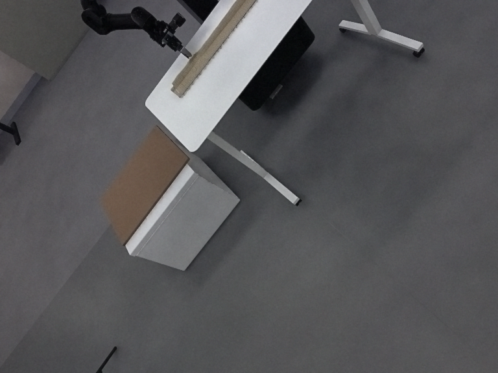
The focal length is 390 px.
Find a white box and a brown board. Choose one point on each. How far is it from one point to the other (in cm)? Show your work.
White box: at (205, 192), depth ≈ 223.8 cm
Brown board: at (135, 179), depth ≈ 239.8 cm
Gap in the image plane ≈ 45.7 cm
Depth gap = 239.8 - 223.8 = 16.0 cm
Straight-line distance = √(gap in the image plane² + depth gap²) = √(45.7² + 16.0²) = 48.4 cm
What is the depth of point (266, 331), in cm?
198.1
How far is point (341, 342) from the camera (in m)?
1.74
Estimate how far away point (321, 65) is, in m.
2.48
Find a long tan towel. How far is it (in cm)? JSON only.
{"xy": [218, 40], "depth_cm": 177.9}
